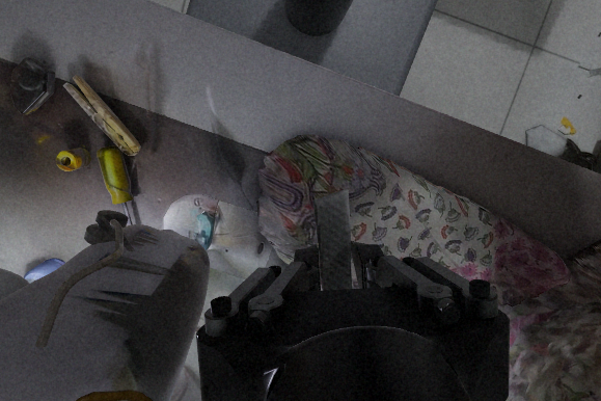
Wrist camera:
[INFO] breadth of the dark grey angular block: 3.8 centimetres
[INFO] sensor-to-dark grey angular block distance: 31.3 centimetres
